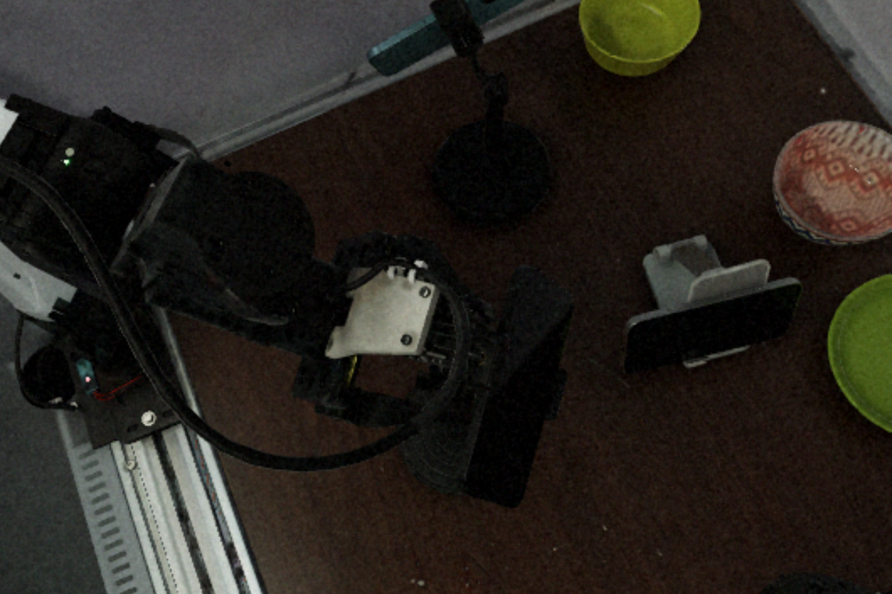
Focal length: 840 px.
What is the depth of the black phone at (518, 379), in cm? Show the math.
True size ≈ 14.8 cm
Edge pixels: (485, 501), (548, 276)
Size in pixels = sqrt((548 - 485)^2 + (501 - 276)^2) = 234 px
Depth = focal length * true size / size in pixels = 840 * 14.8 / 234 = 53.1 cm
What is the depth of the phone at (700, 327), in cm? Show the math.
True size ≈ 15.0 cm
Edge pixels: (621, 348), (797, 303)
Size in pixels = sqrt((797 - 621)^2 + (348 - 303)^2) = 182 px
Depth = focal length * true size / size in pixels = 840 * 15.0 / 182 = 69.2 cm
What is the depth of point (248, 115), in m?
0.950
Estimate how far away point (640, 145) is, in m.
0.822
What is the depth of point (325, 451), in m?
0.764
